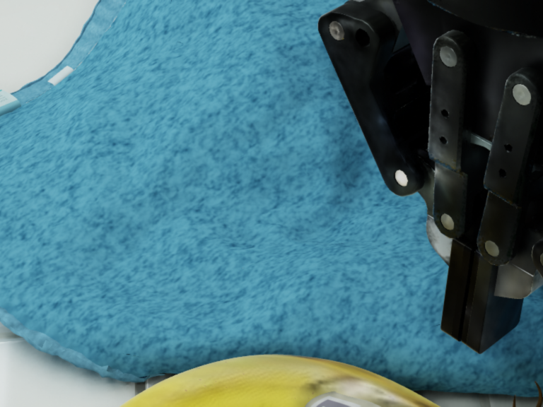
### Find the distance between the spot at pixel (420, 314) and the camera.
55.4 cm

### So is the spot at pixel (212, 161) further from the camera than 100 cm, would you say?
no

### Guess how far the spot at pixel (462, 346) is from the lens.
54.7 cm

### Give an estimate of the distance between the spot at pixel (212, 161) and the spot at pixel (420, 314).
10.0 cm

